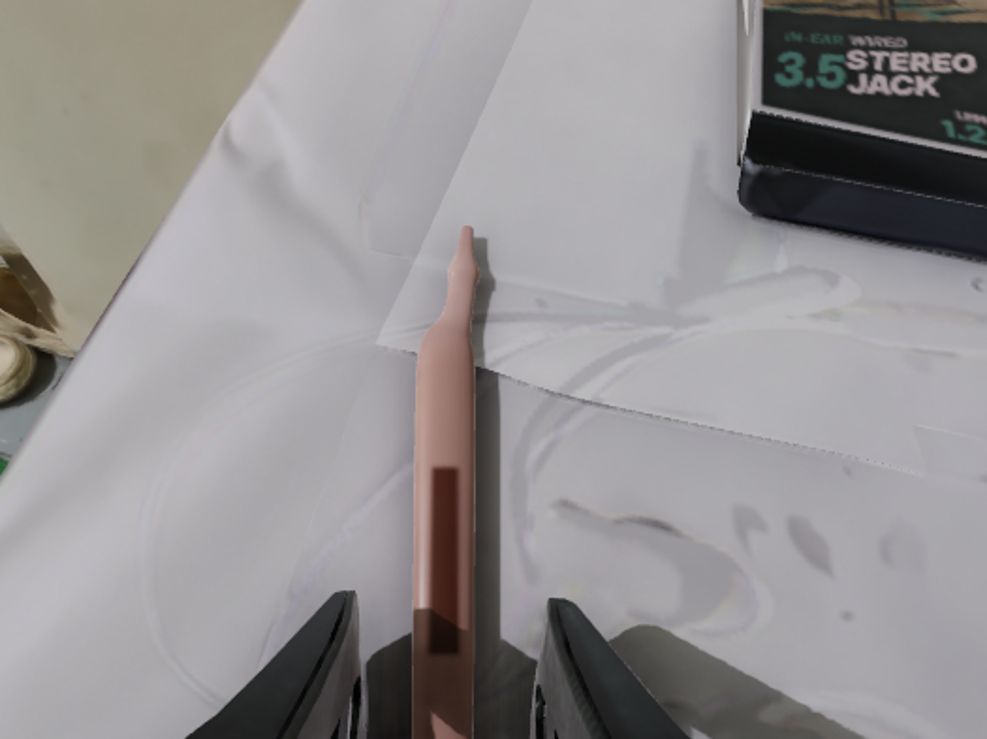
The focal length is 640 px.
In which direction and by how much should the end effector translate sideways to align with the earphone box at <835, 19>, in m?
From here, 0.10m right.
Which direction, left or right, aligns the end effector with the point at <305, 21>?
Left for the point at <305, 21>.
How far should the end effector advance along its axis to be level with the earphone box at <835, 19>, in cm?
Estimated 12cm.
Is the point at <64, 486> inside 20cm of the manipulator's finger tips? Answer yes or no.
yes
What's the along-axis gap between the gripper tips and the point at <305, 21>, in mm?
Still 153mm.
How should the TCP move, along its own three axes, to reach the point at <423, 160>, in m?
It's 0.01m left, 0.06m up and 0.10m forward in the gripper's frame.
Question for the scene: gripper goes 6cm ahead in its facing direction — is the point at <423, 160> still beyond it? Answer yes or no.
yes
